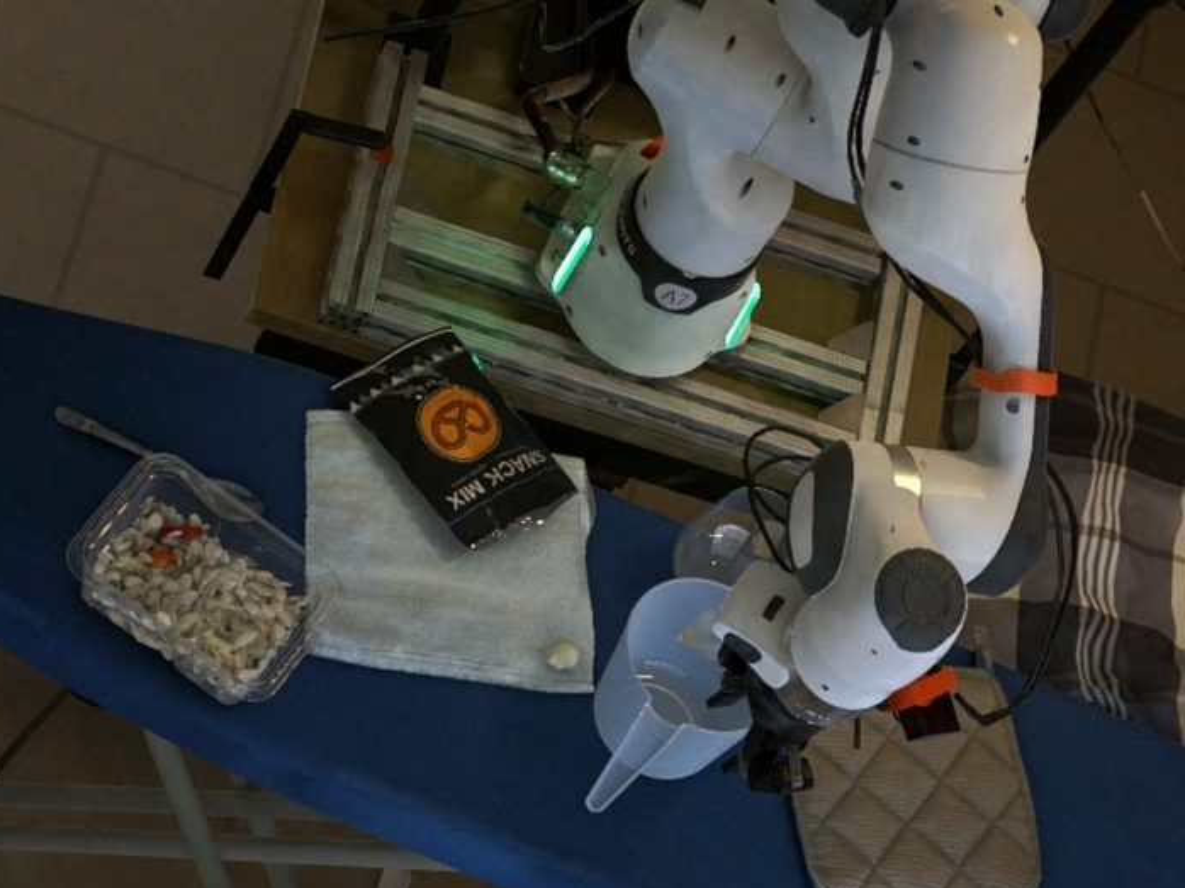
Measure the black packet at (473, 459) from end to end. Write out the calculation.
Actual size ≈ 18.3 cm
Edges: (387, 351), (529, 529)
Apparent size = √((529 − 387)² + (529 − 351)²) = 228 px
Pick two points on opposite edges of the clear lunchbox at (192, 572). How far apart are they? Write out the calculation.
Actual size ≈ 18.8 cm
Edges: (102, 505), (303, 656)
Apparent size = √((303 − 102)² + (656 − 505)²) = 251 px
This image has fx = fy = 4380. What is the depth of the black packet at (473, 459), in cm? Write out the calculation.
Depth = focal length × actual size / apparent size = 4380 × 18.3 / 228 = 351.6 cm
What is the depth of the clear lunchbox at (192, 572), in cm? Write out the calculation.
Depth = focal length × actual size / apparent size = 4380 × 18.8 / 251 = 328.1 cm
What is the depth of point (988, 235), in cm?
300.0
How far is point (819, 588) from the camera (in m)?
3.057
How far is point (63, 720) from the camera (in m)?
4.273
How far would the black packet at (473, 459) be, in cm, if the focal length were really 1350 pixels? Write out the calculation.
Depth = focal length × actual size / apparent size = 1350 × 18.3 / 228 = 108.4 cm
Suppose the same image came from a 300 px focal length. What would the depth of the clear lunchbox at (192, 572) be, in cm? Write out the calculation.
Depth = focal length × actual size / apparent size = 300 × 18.8 / 251 = 22.5 cm
